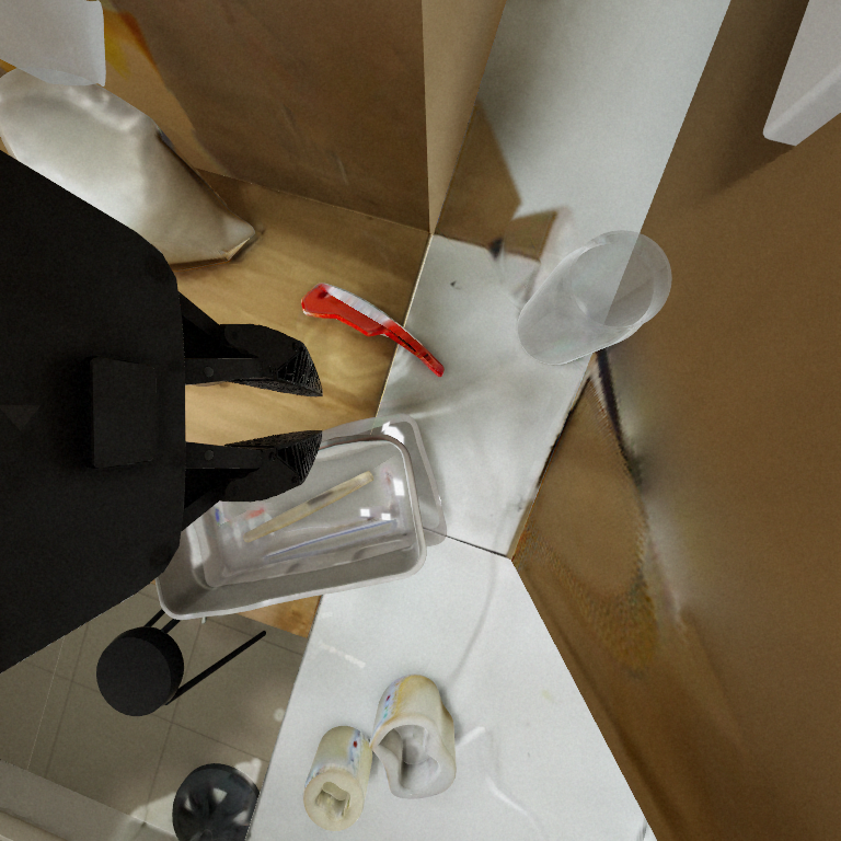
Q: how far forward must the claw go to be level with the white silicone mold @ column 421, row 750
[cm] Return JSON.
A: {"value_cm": 7.0}
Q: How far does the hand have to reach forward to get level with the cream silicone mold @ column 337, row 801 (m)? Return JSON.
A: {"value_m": 0.064}
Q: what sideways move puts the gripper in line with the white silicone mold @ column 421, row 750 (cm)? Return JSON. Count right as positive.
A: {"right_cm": 7.4}
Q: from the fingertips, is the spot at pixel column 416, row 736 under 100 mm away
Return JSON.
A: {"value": false}
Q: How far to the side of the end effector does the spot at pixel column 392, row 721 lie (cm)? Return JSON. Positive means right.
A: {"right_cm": 4.8}
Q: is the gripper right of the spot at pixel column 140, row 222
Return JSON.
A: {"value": true}
